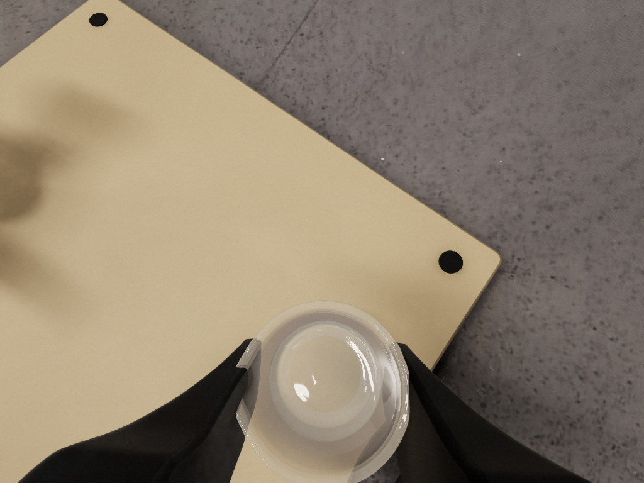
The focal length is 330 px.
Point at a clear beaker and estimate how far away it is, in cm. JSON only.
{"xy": [341, 384], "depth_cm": 12.7}
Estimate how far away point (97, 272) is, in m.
0.204
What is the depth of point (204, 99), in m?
0.242
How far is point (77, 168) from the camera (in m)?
0.226
